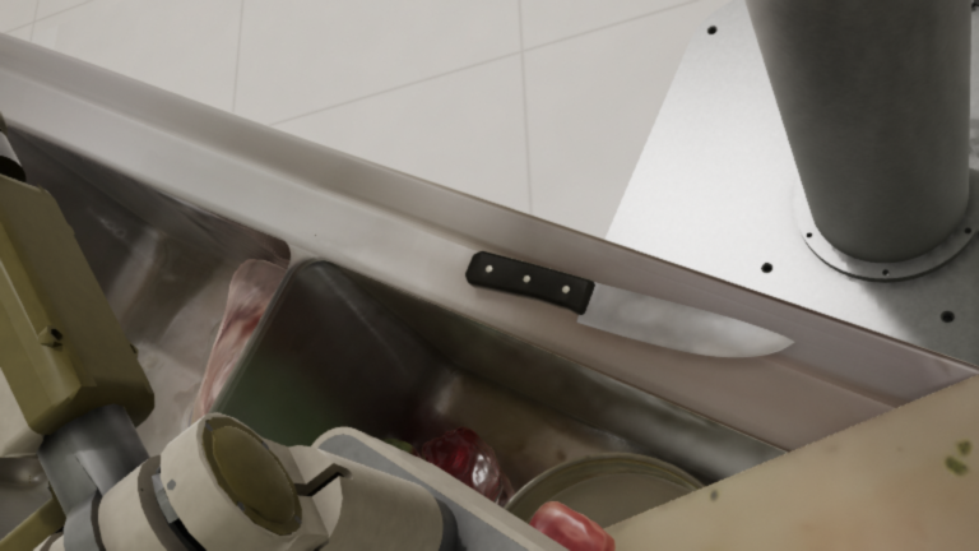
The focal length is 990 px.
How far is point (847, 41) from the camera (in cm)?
67.4
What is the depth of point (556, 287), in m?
0.692
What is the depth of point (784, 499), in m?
0.575
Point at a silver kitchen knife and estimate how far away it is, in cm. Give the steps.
Location: (612, 318)
Endpoints: (466, 269), (773, 353)
Size in the image = √((773 − 466)² + (353 − 269)²) = 318 px
Real size ≈ 22.7 cm
Depth = focal length × real size ÷ size in the image = 990 × 22.7 ÷ 318 = 70.7 cm
